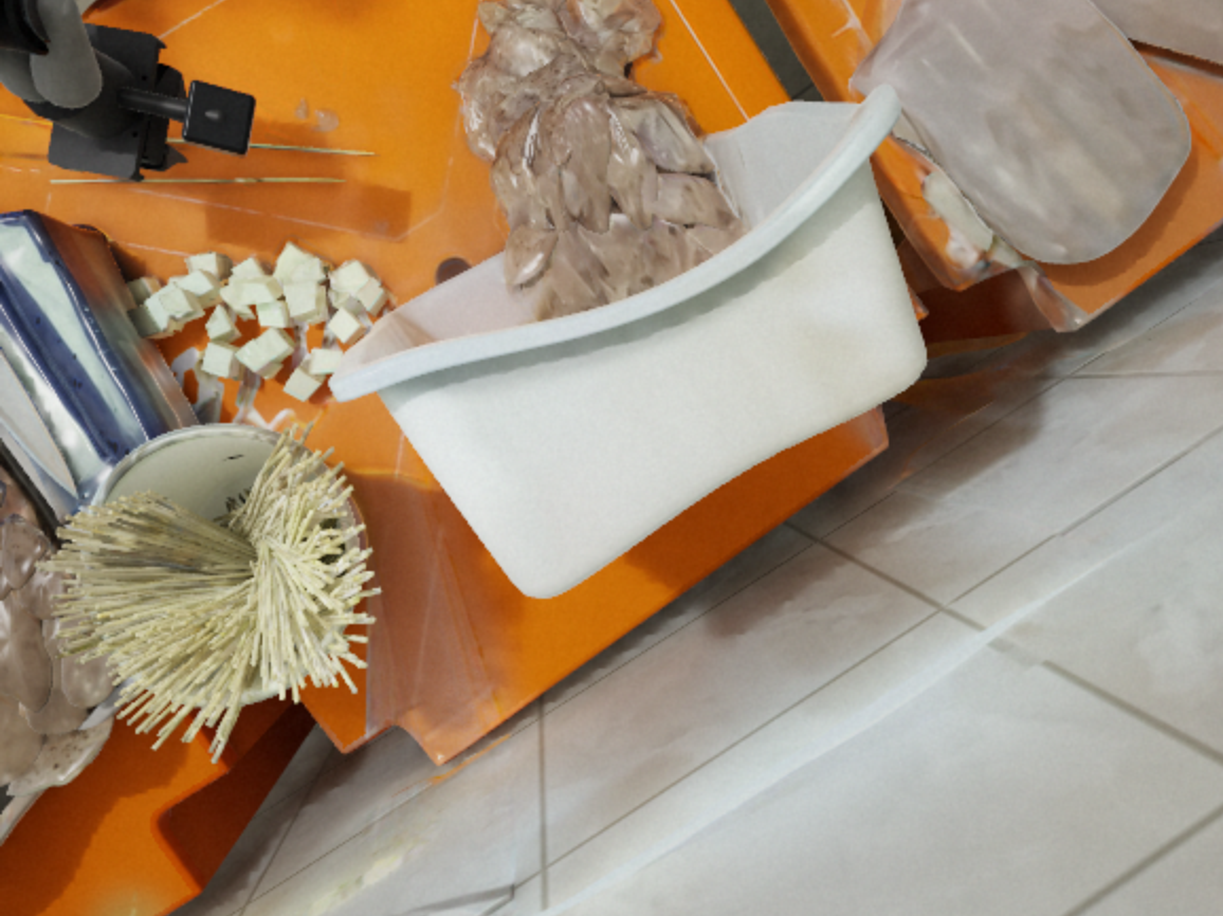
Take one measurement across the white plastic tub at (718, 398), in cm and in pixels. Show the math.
Real size ~ 29.3 cm
Opposite edges: (436, 476), (884, 210)
Apparent size = sqrt((884 - 436)**2 + (476 - 210)**2) = 521 px
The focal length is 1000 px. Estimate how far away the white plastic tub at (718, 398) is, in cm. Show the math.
Depth = focal length * real size / apparent size = 1000 * 29.3 / 521 = 56.2 cm
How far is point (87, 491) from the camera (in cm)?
75.3
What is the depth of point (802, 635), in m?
0.766
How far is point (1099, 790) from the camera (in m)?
0.423
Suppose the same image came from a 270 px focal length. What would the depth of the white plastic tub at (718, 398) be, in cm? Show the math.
Depth = focal length * real size / apparent size = 270 * 29.3 / 521 = 15.2 cm
